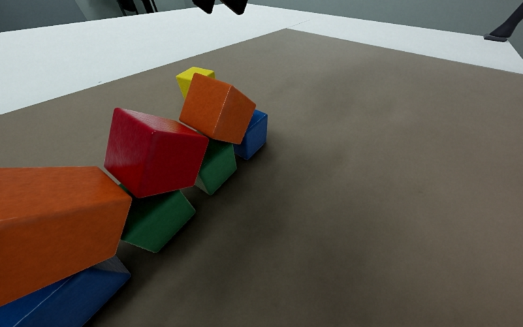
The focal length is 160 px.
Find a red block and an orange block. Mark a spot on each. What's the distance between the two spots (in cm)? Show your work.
Red block: at (143, 148), depth ≈ 10.0 cm
Orange block: at (208, 116), depth ≈ 14.1 cm
Offset across the image ≈ 4.3 cm
Depth offset = 14.1 − 10.0 = 4.1 cm
Total distance = √(offset across the image² + depth offset²) = √(4.3² + 4.1²) = 5.9 cm
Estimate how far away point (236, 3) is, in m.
0.123
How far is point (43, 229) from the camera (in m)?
0.073
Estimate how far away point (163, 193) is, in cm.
13.1
